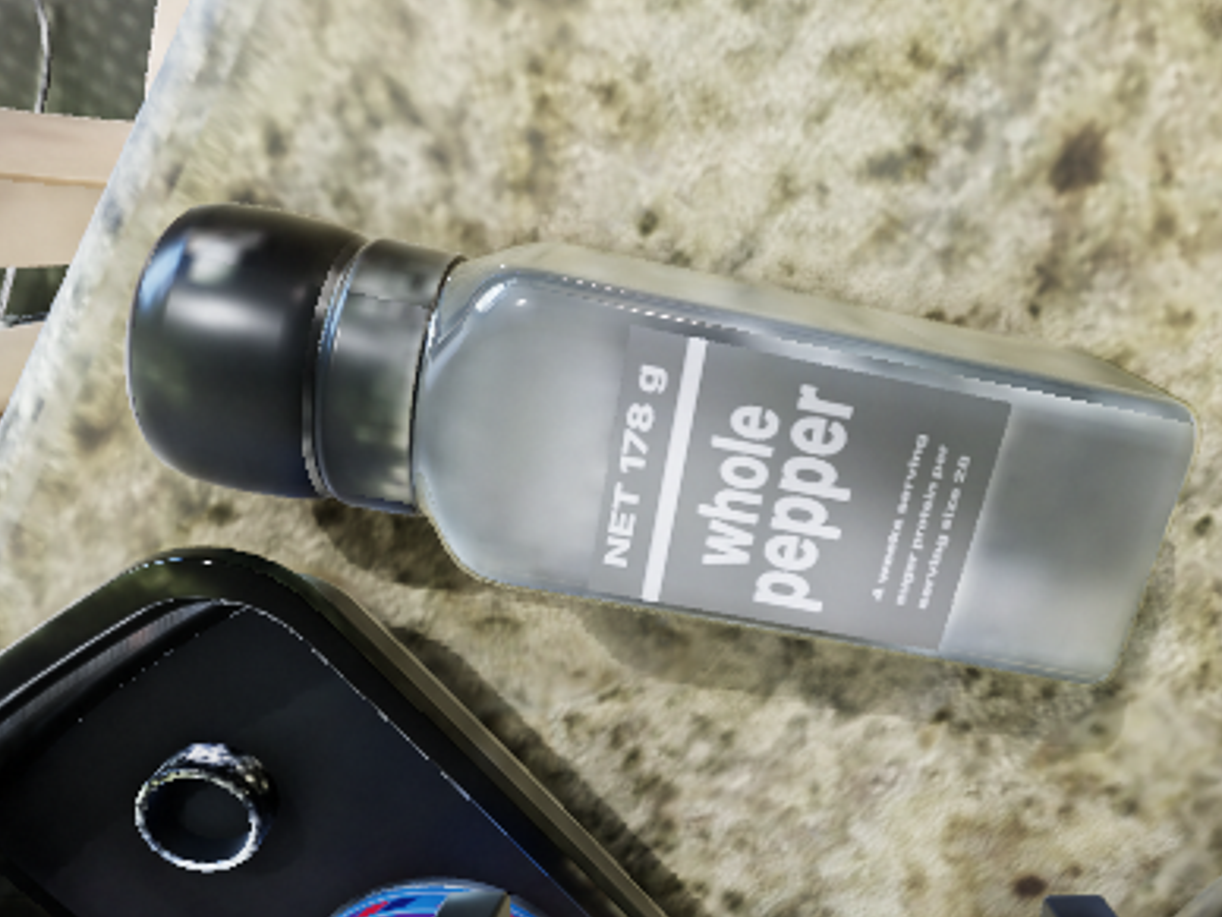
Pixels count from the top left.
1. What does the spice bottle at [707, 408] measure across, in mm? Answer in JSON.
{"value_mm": 62}
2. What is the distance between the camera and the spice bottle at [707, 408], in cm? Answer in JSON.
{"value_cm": 16.5}
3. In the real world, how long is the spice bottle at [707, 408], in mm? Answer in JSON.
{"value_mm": 126}
